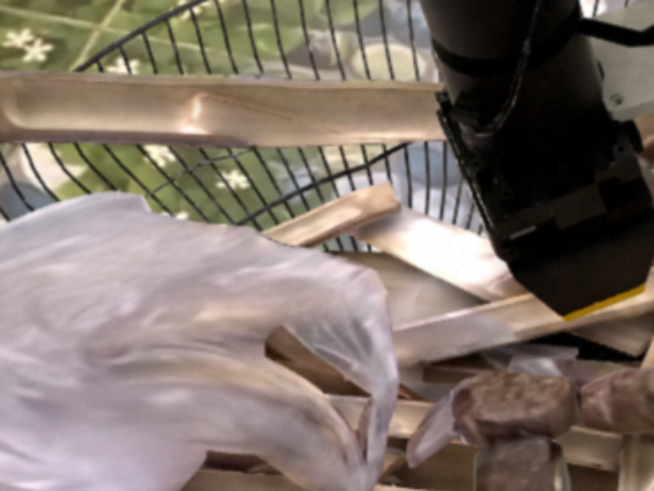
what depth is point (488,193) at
It's about 0.940 m away.
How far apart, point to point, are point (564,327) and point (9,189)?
0.585 m or so.
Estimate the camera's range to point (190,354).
0.956 m.
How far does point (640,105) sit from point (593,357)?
Estimated: 0.164 m.
